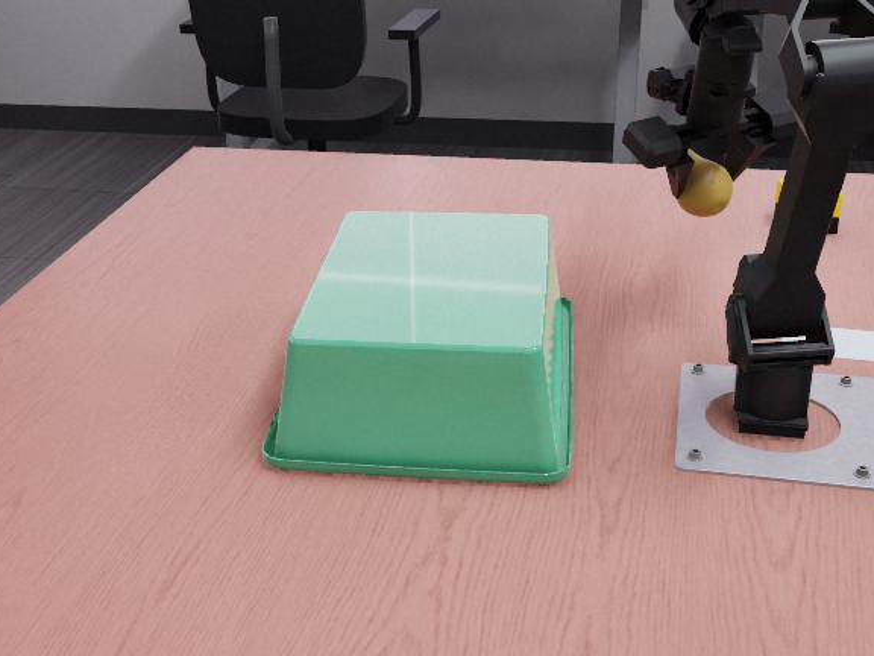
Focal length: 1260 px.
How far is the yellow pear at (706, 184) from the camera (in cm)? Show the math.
Actual span ≈ 6.3 cm
Opposite edges: (700, 217), (712, 161)
Span in pixels = sqrt((712 - 700)^2 + (217 - 161)^2) = 57 px
Depth = focal length * actual span / span in pixels = 1260 * 6.3 / 57 = 139.3 cm
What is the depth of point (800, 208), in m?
1.110
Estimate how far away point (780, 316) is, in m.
1.189
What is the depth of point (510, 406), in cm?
115.7
